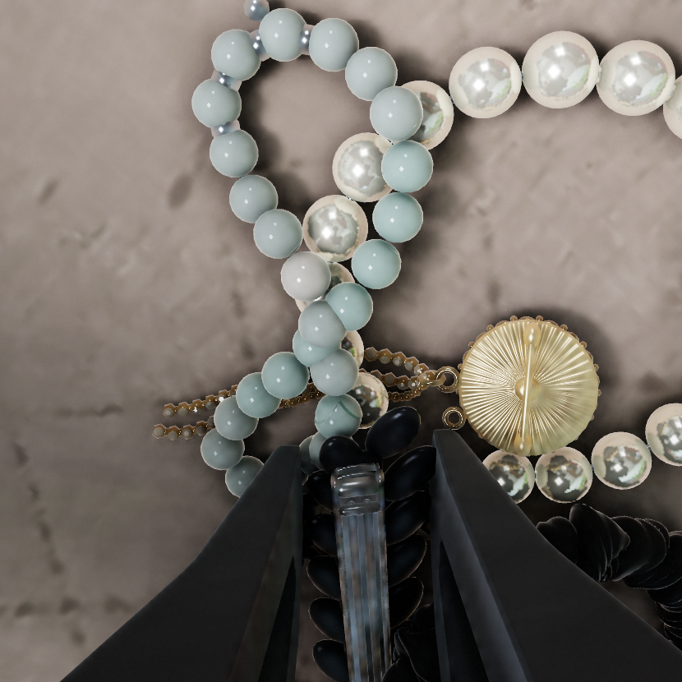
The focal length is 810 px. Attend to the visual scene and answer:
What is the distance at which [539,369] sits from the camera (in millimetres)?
107

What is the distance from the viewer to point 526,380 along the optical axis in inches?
4.14

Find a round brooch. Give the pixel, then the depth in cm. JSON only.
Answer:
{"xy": [523, 370], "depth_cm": 10.7}

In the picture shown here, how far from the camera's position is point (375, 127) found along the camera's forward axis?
0.303ft

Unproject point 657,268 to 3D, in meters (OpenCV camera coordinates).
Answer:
(0.044, -0.010, 0.111)

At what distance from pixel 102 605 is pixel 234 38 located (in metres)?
0.090

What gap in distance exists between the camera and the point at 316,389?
0.116 m

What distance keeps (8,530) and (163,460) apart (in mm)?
27

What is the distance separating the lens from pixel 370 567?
0.362ft

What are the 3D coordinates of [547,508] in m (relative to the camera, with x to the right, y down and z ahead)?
(0.032, 0.026, 0.125)

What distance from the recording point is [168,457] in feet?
0.403

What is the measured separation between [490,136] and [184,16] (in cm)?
4.2

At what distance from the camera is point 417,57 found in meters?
0.102

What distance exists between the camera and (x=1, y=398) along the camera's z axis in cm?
11.9

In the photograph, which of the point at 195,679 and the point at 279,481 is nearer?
the point at 195,679

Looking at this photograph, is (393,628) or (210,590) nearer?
(210,590)

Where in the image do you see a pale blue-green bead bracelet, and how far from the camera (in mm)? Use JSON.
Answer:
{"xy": [363, 67], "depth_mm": 92}

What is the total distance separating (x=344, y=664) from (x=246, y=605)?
0.201 feet

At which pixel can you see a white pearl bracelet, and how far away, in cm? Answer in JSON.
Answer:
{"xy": [625, 74], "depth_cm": 9.4}

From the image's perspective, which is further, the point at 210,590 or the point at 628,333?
the point at 628,333

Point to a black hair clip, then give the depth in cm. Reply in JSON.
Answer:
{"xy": [366, 627], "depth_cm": 12.0}
